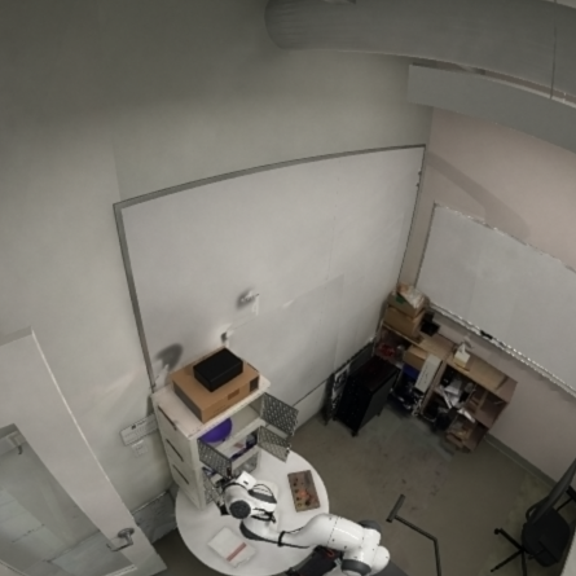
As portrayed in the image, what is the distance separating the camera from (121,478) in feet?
5.099

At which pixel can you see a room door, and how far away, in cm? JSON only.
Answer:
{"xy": [9, 504], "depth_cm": 82.6}

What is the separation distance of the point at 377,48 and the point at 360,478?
9.851ft

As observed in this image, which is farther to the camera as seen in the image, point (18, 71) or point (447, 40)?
point (447, 40)

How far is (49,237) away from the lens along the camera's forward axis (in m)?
0.879

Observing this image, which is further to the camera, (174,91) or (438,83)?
(174,91)

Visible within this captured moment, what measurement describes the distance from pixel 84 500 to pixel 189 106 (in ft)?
4.957

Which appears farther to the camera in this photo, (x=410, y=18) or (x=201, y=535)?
(x=201, y=535)

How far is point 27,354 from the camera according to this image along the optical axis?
27.04 inches

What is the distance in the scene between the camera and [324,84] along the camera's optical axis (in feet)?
4.951

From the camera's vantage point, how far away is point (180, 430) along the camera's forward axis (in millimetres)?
1310

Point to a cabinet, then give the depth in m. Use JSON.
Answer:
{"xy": [167, 404], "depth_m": 1.413}

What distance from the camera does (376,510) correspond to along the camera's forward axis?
2509 millimetres

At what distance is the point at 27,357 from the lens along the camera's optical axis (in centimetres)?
69.0

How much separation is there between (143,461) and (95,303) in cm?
104.4

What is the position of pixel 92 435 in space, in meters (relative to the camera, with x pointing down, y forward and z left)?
(0.647, 1.296, 0.837)

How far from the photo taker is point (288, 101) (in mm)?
1388

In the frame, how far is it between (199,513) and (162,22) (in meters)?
2.298

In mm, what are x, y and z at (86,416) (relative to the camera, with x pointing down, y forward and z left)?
(528, 1232, 818)

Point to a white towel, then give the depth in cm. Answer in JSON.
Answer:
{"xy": [232, 554], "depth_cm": 151.9}

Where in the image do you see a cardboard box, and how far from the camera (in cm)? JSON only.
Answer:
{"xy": [246, 382], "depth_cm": 144.9}
